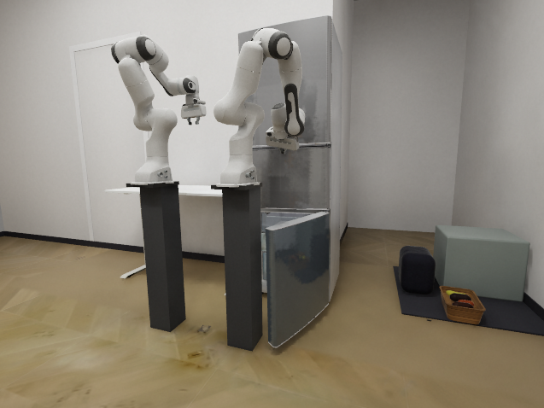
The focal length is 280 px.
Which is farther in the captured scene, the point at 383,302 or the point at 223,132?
the point at 223,132

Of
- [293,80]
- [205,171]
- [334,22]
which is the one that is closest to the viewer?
[293,80]

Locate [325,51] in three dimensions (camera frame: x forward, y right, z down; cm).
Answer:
(155.5, 29.7, -84.2)

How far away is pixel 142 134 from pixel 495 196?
3254mm

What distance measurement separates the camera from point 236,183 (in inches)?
48.87

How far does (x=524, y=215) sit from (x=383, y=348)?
4.607 feet

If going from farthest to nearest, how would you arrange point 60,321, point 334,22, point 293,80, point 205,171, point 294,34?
point 205,171
point 334,22
point 60,321
point 294,34
point 293,80

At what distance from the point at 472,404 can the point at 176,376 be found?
1.212m

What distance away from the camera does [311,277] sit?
1.550 m

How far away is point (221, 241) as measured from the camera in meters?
2.648

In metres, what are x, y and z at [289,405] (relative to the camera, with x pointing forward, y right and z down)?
(1.096, 0.070, 0.784)

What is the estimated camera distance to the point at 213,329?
159.6cm

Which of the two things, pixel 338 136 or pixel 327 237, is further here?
pixel 338 136

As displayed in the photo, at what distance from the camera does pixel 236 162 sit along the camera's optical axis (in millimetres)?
1292

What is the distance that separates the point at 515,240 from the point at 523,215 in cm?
23.2

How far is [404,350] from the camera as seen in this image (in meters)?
1.406

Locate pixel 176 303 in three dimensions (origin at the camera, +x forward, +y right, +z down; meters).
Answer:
(1.614, -0.549, 0.571)

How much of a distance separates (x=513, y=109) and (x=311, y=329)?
2.201 m

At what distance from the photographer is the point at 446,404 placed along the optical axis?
109.3cm

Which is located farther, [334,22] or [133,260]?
[133,260]

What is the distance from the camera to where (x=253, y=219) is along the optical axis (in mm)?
1350

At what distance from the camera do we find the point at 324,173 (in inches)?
64.91

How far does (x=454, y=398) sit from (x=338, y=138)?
1.537 meters
